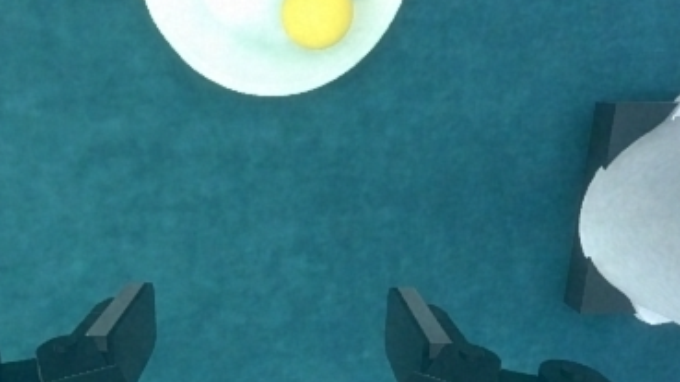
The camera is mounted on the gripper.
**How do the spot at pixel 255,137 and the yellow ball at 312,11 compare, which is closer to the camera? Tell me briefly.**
The yellow ball at 312,11 is closer.

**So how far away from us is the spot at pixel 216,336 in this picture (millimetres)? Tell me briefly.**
433 millimetres.

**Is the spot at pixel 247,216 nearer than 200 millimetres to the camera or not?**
No

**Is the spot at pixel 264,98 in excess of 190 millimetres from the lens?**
Yes

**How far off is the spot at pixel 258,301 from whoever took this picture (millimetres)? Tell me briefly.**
Close to 433 millimetres.

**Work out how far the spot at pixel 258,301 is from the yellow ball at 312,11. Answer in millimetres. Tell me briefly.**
They're about 238 millimetres apart.

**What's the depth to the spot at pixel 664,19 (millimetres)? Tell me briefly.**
437 millimetres, roughly.

